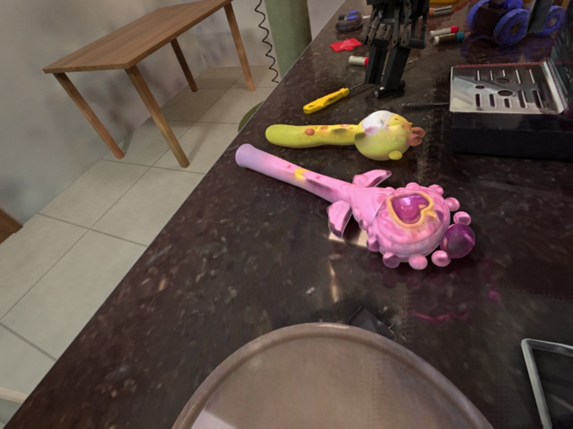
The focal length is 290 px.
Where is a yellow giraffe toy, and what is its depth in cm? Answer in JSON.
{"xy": [379, 130], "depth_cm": 32.7}
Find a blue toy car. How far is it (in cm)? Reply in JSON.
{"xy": [503, 28], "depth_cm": 47.4}
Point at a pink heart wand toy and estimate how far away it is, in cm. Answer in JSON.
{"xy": [403, 222], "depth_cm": 25.2}
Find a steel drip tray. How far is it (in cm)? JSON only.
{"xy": [458, 102], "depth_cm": 35.2}
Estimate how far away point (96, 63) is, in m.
1.563
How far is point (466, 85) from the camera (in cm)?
37.4
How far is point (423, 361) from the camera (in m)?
0.088
